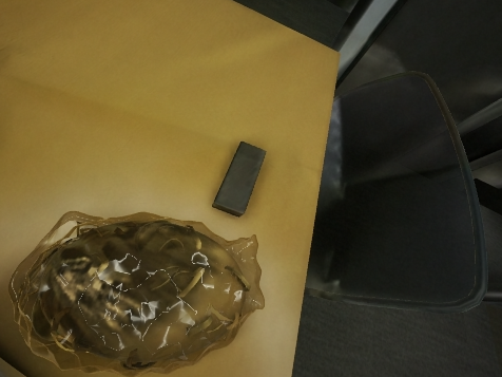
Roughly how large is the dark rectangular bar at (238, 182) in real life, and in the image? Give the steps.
Real size ≈ 12.8 cm
Edge pixels: (226, 212), (253, 145)
Size in pixels = √((253 - 226)² + (212 - 145)²) = 72 px
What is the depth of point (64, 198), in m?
0.324
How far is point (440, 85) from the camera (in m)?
1.258
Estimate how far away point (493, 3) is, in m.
0.941
